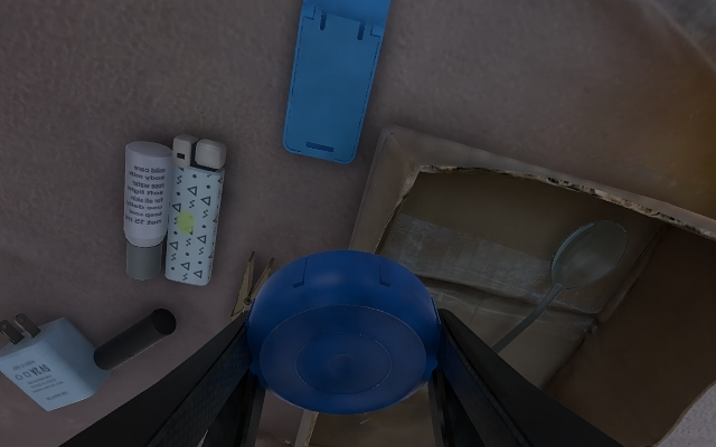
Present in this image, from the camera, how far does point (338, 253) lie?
0.083 meters

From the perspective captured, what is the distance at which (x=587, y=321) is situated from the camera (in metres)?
0.230

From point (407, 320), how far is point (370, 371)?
0.063ft

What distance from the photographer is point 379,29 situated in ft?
0.504

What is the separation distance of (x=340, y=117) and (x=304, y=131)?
0.019 m

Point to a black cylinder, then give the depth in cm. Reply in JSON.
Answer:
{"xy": [115, 355], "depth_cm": 21.2}

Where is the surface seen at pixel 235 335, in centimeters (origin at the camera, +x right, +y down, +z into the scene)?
(-2.8, 2.5, 8.0)

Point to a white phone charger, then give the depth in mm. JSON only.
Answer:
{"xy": [75, 376], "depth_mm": 213}

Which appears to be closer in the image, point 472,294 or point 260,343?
point 260,343

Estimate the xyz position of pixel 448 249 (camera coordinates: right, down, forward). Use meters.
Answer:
(0.052, 0.015, 0.205)

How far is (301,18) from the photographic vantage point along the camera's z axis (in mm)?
151

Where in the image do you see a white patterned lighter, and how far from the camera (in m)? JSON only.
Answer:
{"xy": [198, 191], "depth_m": 0.176}

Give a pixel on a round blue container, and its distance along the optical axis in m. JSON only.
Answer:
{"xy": [357, 323], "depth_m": 0.079}

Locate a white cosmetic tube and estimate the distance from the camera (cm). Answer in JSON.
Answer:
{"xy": [152, 218], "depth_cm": 17.6}

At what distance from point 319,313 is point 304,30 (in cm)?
12.9

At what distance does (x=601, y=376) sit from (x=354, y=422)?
170 mm

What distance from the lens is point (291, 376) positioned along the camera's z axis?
0.288ft

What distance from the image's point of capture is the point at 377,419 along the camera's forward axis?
26.6 cm

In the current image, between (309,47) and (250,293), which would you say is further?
(250,293)

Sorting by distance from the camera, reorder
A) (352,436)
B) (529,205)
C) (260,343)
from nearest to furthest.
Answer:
(260,343)
(529,205)
(352,436)

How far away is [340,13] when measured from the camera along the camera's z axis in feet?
0.504

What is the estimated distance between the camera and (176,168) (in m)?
0.171

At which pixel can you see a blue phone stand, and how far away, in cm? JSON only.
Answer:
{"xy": [350, 38], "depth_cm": 15.5}
